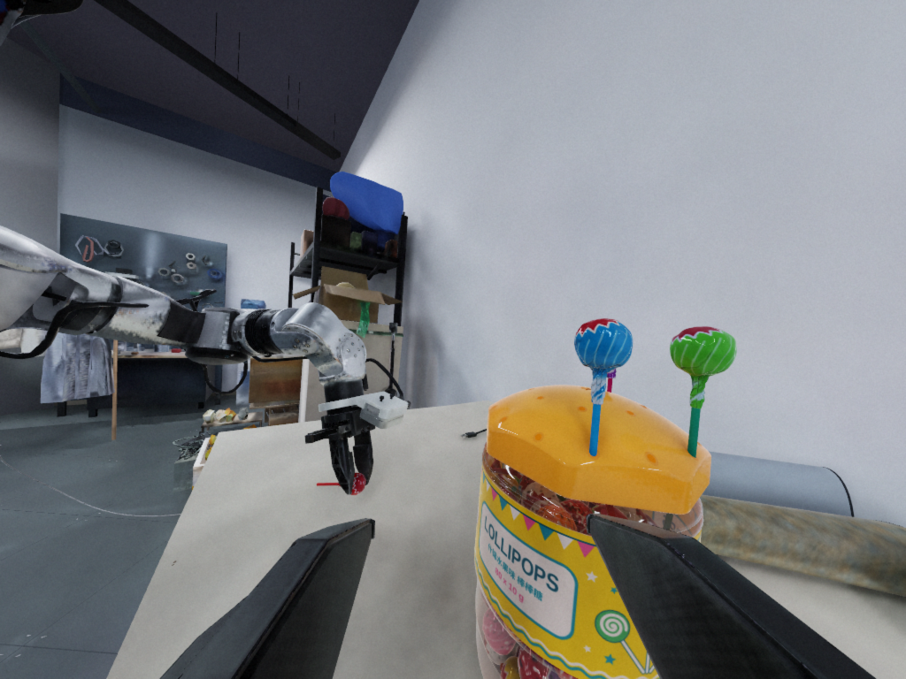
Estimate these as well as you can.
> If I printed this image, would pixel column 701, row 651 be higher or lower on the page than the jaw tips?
lower
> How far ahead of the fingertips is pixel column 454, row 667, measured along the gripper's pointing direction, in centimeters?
around 13.9 cm
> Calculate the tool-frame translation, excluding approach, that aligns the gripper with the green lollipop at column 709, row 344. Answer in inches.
4.9 in right, 2.3 in up
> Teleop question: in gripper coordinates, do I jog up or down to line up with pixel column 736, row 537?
down
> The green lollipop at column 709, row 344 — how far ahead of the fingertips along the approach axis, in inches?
around 2.1 in
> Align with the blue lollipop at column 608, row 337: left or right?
right
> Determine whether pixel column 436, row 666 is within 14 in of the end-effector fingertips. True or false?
true
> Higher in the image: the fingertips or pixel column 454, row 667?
the fingertips
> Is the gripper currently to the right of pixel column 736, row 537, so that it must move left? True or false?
false
